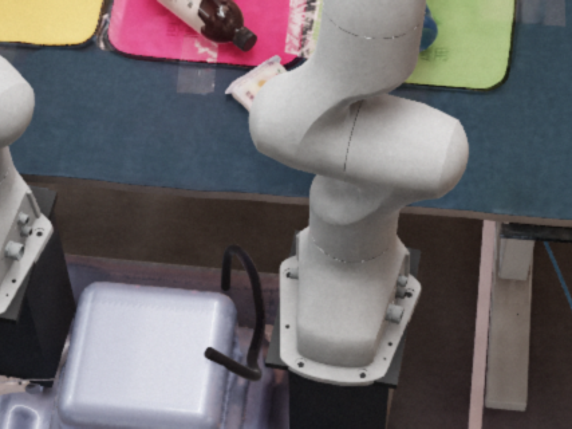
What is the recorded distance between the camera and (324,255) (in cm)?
212.0

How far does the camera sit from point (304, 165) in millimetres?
1960

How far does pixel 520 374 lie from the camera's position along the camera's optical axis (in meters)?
2.971

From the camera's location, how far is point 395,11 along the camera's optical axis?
1.777 meters

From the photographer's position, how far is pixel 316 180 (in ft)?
6.807

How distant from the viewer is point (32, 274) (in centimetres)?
227.2

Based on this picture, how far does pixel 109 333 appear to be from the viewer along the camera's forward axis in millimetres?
2189

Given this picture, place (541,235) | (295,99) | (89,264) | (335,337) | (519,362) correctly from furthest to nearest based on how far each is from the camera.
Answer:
(519,362)
(89,264)
(541,235)
(335,337)
(295,99)

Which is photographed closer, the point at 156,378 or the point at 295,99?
the point at 295,99

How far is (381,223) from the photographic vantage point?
2.040 m

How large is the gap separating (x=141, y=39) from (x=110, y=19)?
0.195 ft

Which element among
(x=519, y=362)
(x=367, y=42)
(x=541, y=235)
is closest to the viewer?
(x=367, y=42)

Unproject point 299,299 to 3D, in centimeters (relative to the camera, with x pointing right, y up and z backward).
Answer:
(1.7, -10.7, -216.1)

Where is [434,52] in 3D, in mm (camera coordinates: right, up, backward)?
(214, 232, -2460)

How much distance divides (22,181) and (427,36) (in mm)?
616

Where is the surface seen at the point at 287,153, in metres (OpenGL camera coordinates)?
(0.002, 0.070, -1.953)

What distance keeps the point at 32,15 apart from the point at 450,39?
1.999 feet

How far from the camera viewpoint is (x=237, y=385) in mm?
2245

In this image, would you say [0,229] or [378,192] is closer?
[378,192]

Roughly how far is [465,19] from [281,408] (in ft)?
2.082

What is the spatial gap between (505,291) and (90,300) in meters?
1.063

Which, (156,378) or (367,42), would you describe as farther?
(156,378)

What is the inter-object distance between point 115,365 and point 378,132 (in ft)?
1.615
